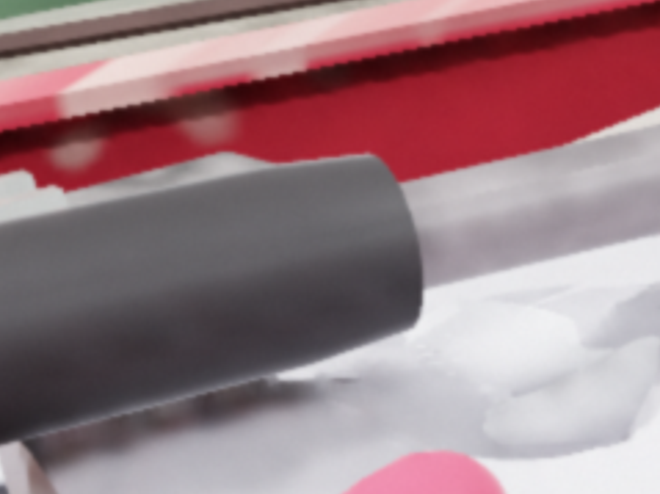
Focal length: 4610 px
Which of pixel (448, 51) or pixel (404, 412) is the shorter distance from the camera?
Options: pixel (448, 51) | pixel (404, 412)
pixel (404, 412)
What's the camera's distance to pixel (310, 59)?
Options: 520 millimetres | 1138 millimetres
520 millimetres
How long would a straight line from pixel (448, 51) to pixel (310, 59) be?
19 millimetres
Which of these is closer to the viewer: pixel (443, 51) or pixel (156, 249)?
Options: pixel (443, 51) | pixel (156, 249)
pixel (156, 249)
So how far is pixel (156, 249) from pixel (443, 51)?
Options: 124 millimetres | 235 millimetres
124 millimetres
